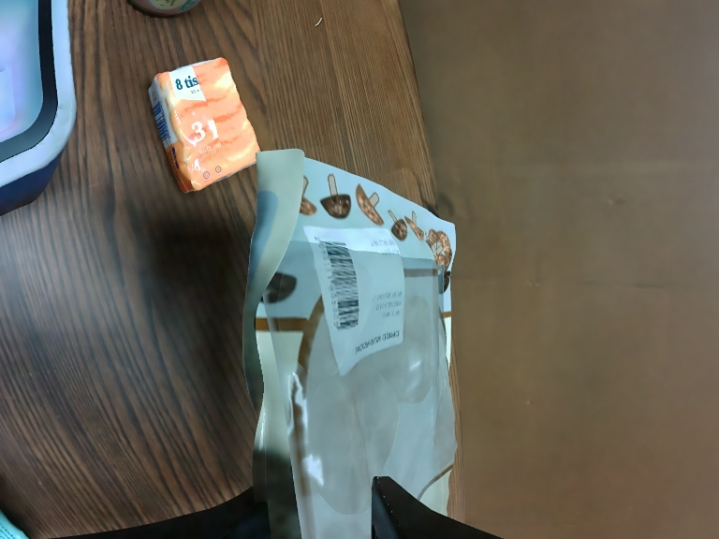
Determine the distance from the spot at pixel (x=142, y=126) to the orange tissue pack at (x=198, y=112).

3.7 centimeters.

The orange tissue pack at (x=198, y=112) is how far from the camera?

18.1 centimeters.

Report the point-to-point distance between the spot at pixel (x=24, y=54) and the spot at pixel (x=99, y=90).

8.5 centimeters.

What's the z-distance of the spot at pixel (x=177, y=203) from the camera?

20.2 centimeters.

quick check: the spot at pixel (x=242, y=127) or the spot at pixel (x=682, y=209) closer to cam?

The spot at pixel (x=242, y=127).

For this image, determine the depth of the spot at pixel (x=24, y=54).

7.6 centimeters.

